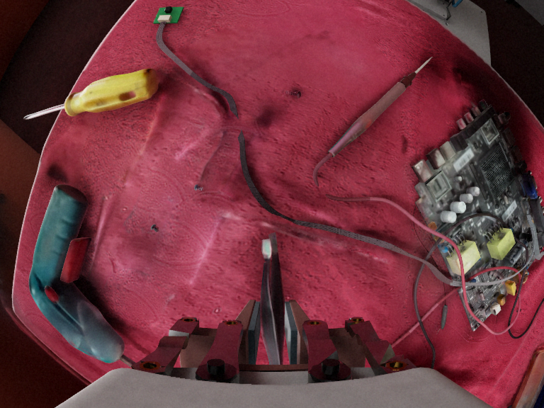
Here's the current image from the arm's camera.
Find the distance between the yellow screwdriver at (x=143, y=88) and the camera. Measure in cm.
17.0
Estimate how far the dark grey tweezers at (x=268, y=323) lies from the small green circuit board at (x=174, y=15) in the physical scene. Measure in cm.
26.9
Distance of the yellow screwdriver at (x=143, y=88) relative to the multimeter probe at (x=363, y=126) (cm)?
16.9
